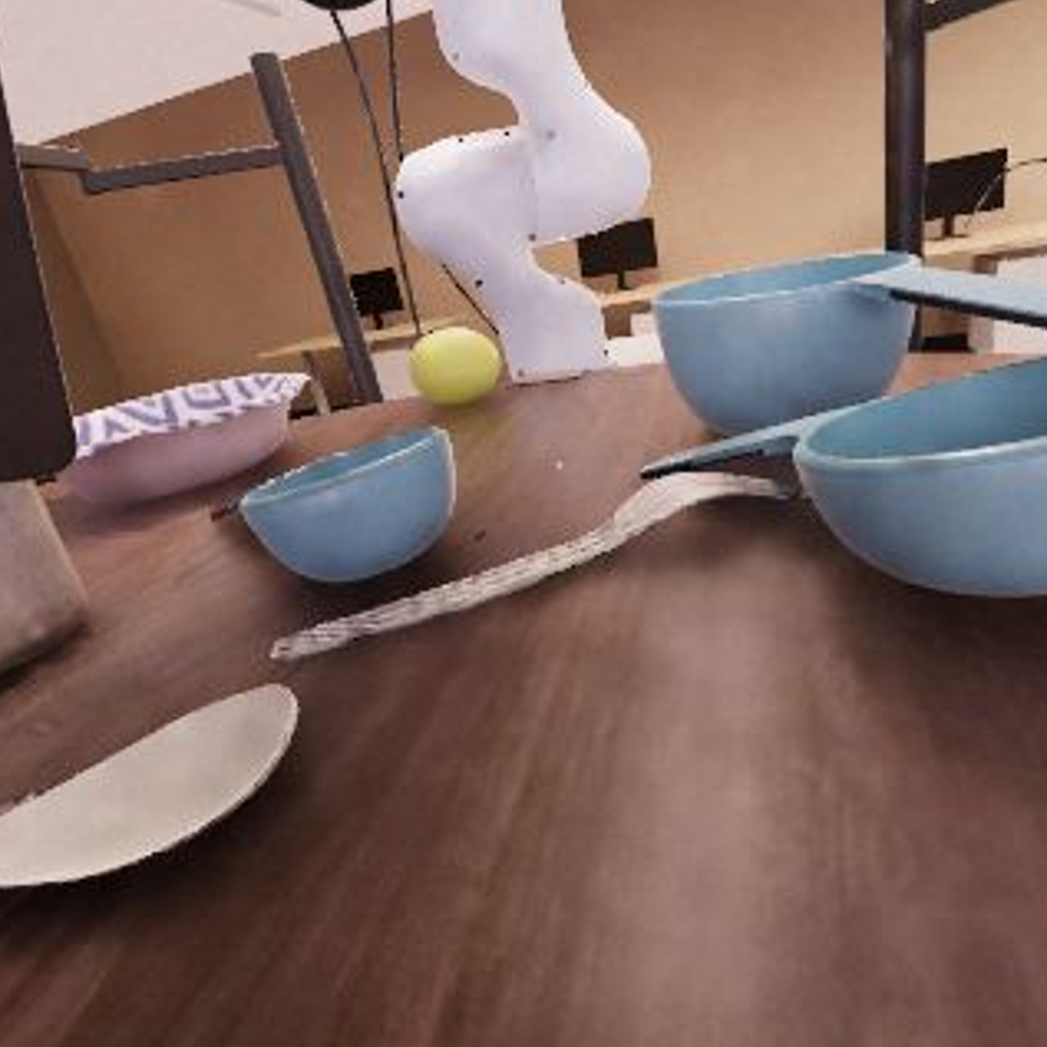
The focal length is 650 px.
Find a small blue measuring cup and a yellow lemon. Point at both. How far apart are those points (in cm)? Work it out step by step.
Small blue measuring cup: at (378, 526), depth ≈ 17.1 cm
Yellow lemon: at (464, 374), depth ≈ 37.8 cm
Gap across the image ≈ 7.9 cm
Depth gap = 37.8 - 17.1 = 20.7 cm
Straight-line distance = √(gap across the image² + depth gap²) = √(7.9² + 20.7²) = 22.2 cm
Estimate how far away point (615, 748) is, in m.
0.115
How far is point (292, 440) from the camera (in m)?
0.391
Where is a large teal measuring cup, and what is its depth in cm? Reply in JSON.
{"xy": [807, 328], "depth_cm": 20.0}
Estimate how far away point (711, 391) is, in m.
0.226
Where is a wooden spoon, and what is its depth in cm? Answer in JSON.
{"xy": [150, 814], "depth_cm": 11.8}
